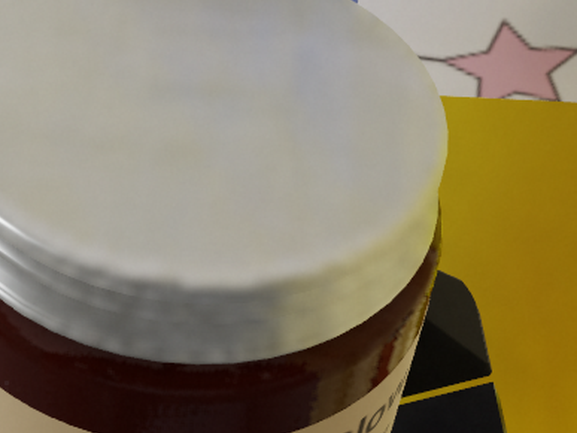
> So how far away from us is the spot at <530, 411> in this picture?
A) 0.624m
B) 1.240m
A
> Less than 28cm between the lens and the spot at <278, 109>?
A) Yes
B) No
A
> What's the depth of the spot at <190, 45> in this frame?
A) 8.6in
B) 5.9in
B
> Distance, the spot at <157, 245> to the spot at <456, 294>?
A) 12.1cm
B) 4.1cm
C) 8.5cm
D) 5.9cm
A
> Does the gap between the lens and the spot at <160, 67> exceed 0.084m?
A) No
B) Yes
B
